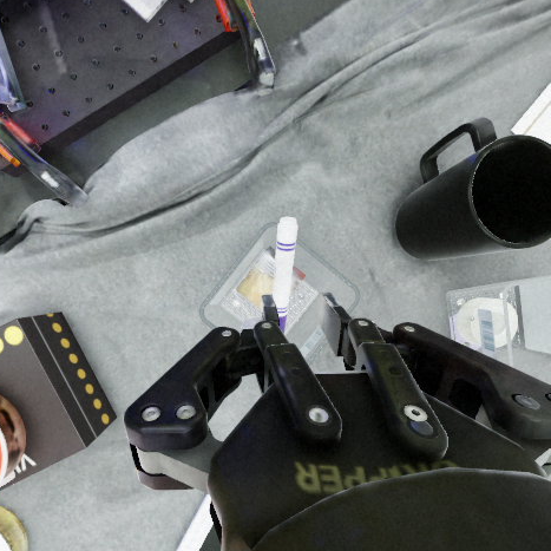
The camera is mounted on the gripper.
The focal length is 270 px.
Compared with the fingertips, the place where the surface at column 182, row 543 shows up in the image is lower.
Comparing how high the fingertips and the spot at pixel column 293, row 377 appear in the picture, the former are higher.
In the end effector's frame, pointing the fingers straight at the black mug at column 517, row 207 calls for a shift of 206 mm to the right and 53 mm up.
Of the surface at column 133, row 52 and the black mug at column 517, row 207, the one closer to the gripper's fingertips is the black mug at column 517, row 207.
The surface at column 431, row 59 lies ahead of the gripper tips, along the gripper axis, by 211 mm.
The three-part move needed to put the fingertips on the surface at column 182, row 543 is 103 mm to the left, 293 mm down and 13 mm forward.
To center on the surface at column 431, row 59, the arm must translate right.
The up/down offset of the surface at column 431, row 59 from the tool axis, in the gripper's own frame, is 195 mm up.
